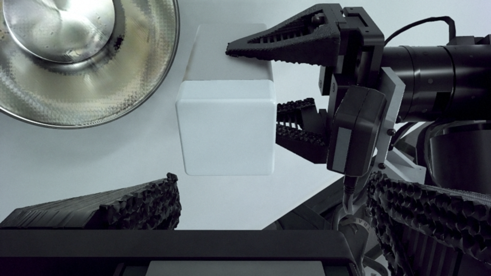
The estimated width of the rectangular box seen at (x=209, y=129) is 0.059 m.
